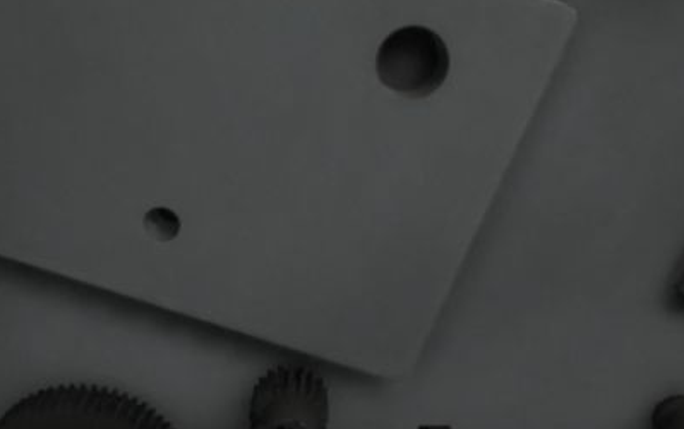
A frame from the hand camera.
* **closer one (the small grey gear near (x=290, y=392), point (x=280, y=9)):** Point (x=280, y=9)
* **point (x=450, y=222) camera range:** 15.9 cm
* **point (x=220, y=350)–the small grey gear near (x=290, y=392) distance:** 2.4 cm
* **point (x=220, y=350) distance to camera:** 18.5 cm
* **depth to point (x=19, y=36):** 14.0 cm
* **point (x=666, y=258) behind point (x=222, y=186) (depth):** 2.6 cm
* **point (x=21, y=306) depth from viewpoint:** 17.7 cm
